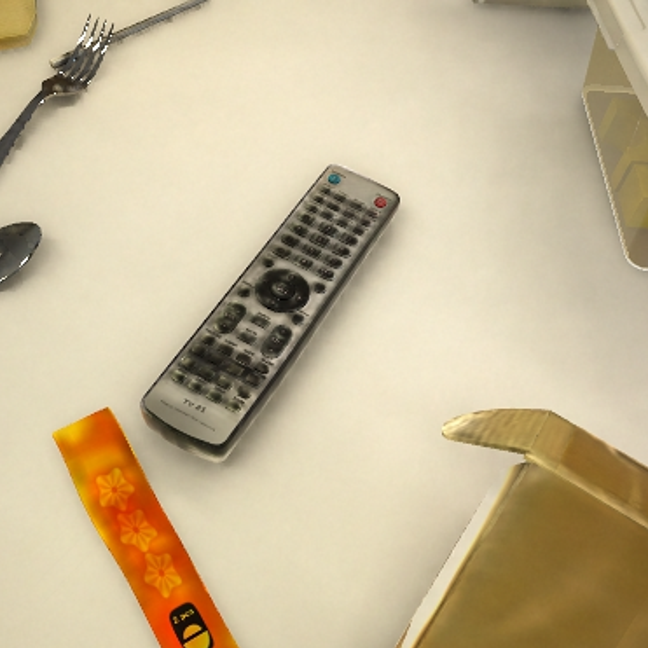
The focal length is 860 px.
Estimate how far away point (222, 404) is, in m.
0.422
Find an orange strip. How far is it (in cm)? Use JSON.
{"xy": [144, 528], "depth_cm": 40.2}
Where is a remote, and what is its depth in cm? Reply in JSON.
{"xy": [250, 315], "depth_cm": 45.4}
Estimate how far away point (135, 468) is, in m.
0.421
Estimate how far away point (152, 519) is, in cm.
40.6
